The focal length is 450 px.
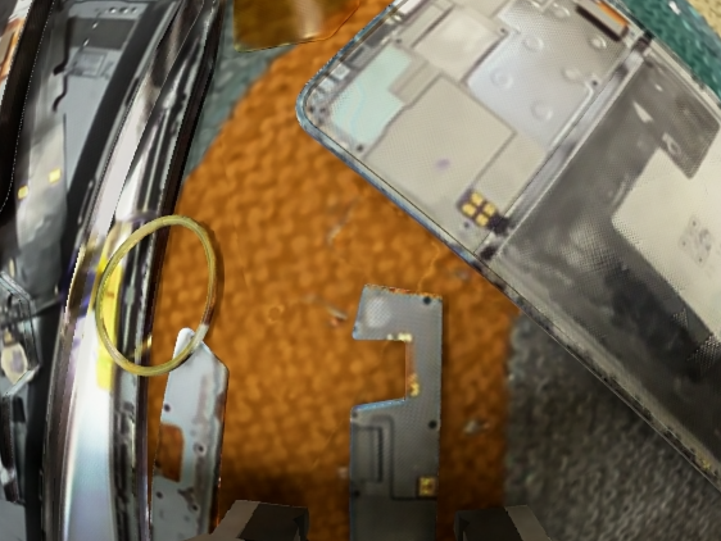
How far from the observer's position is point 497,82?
3.27 inches

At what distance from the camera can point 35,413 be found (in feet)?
0.263

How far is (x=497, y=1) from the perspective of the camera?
0.084 metres

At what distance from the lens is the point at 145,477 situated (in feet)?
0.284

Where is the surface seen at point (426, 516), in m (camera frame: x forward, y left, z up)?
(0.081, -0.013, -0.050)

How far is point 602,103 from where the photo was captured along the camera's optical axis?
8.1 cm

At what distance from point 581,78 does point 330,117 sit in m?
0.055

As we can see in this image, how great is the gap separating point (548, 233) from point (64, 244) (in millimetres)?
100

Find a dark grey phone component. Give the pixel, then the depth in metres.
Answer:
(402,453), 0.081 metres

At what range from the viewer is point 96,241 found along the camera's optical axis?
81mm

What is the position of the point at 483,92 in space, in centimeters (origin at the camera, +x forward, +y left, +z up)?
(8.3, -2.4, 3.6)

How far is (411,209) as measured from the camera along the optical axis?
0.082 metres

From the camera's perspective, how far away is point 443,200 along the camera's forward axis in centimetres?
8.3

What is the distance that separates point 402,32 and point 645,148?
5.9 centimetres
